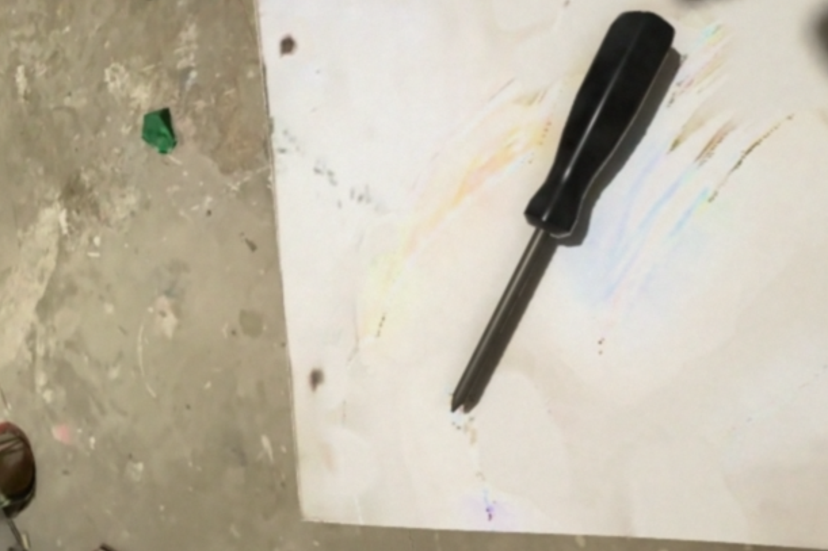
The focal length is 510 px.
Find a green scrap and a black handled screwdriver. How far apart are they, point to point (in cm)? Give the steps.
Green scrap: pixel (152, 131), depth ≈ 65.9 cm
Black handled screwdriver: pixel (651, 41), depth ≈ 18.7 cm
Difference across the image ≈ 41.0 cm
Depth difference = 65.9 − 18.7 = 47.2 cm
Straight-line distance = √(difference across the image² + depth difference²) = √(41.0² + 47.2²) = 62.5 cm
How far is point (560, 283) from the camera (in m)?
0.220
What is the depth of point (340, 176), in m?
0.252
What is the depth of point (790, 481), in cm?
19.4
